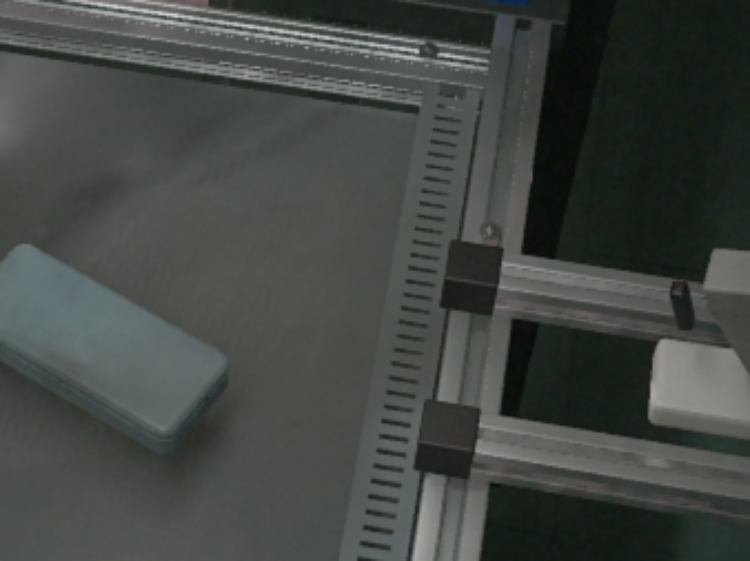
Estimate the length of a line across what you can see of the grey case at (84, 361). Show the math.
Real span ≈ 7.4 cm
Edge pixels: (64, 397), (122, 297)
Span in pixels = √((122 − 64)² + (397 − 297)²) = 116 px
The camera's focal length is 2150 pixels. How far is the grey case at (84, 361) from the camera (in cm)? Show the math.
Distance from the camera = focal length × real span / span in pixels = 2150 × 7.4 / 116 = 137.2 cm
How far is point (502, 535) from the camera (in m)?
2.140
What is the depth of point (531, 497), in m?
2.166
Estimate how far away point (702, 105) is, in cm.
247.9
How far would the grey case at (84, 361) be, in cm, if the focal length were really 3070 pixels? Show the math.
Distance from the camera = focal length × real span / span in pixels = 3070 × 7.4 / 116 = 195.8 cm
